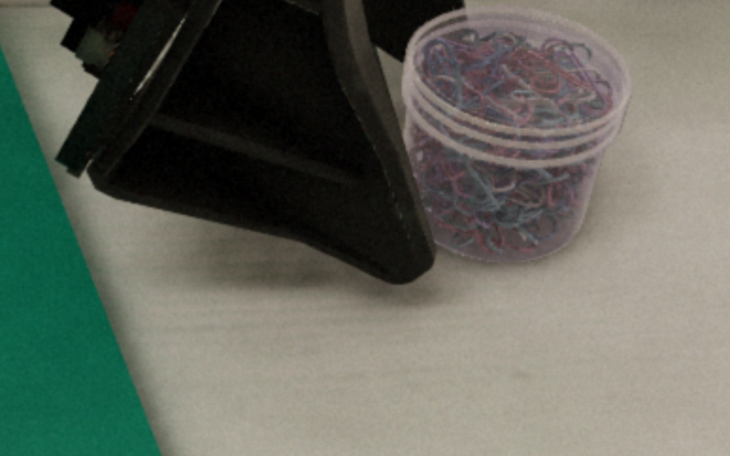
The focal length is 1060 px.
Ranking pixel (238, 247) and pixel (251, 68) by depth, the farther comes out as pixel (238, 247).
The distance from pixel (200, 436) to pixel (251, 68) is 8 centimetres.
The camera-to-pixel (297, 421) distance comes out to 23 centimetres.
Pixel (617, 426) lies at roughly 24 centimetres from the camera.
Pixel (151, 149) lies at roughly 23 centimetres from the camera.
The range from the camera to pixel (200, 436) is 23 centimetres.
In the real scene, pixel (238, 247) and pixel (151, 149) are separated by 5 centimetres, point to point.
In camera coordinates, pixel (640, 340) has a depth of 26 centimetres.
